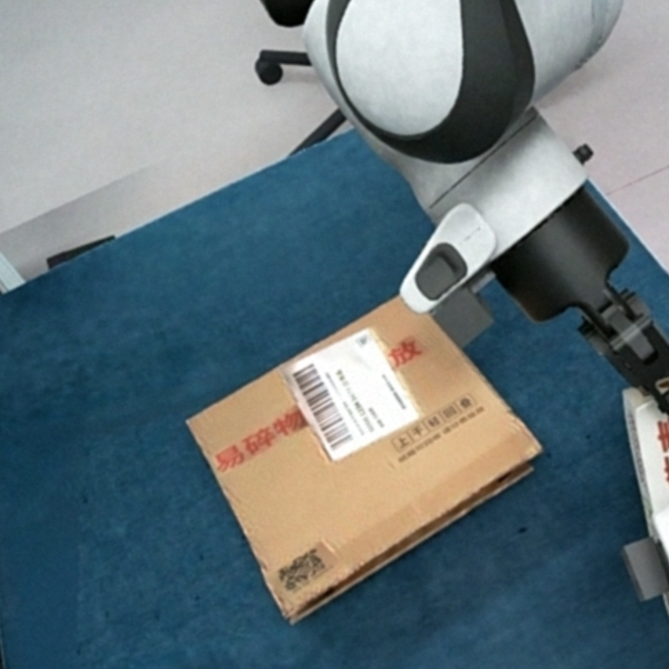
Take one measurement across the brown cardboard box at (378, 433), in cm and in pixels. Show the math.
Actual size ≈ 19.9 cm
Endpoints: (240, 522), (478, 370)
Size in the image = sqrt((478 - 240)^2 + (522 - 370)^2) = 282 px
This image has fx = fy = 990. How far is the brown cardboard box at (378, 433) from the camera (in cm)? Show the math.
Distance = focal length * actual size / size in the image = 990 * 19.9 / 282 = 69.9 cm
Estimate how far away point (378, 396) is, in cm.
72.7
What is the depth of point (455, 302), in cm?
55.4
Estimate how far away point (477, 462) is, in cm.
67.7
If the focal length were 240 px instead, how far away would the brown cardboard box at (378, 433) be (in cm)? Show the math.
Distance = focal length * actual size / size in the image = 240 * 19.9 / 282 = 16.9 cm
